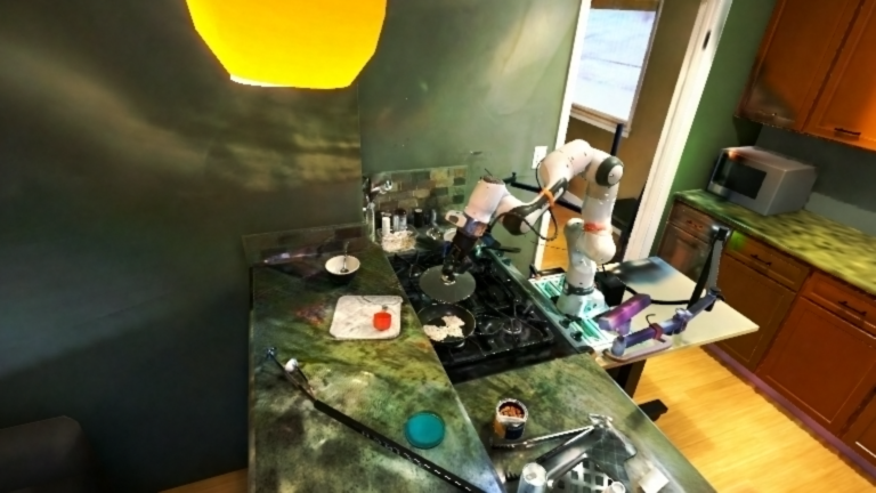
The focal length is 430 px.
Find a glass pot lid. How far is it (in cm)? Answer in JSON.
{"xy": [427, 282], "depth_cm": 143.8}
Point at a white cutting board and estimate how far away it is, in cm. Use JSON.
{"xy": [346, 320], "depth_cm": 129.3}
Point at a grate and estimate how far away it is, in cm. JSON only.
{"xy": [432, 258], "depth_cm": 190.6}
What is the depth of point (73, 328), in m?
1.436
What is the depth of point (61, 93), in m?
1.134
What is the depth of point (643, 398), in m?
2.491
